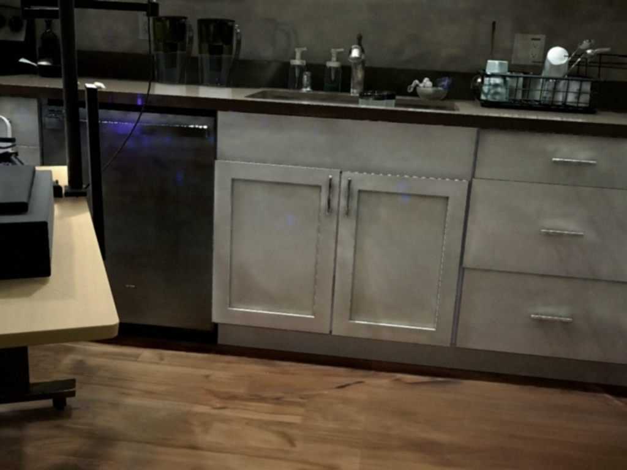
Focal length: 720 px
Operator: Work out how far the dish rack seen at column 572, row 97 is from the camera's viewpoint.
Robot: The camera is 2.51 m from the dish rack seen at column 572, row 97.
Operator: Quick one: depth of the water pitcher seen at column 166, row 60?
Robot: 2.80 m.
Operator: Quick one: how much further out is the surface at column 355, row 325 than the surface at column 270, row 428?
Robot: My estimate is 0.37 m.
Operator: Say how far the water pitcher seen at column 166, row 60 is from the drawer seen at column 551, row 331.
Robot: Approximately 1.73 m.
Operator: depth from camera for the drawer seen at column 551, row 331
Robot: About 2.43 m from the camera.
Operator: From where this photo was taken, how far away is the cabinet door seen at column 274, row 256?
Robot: That's 2.49 m.
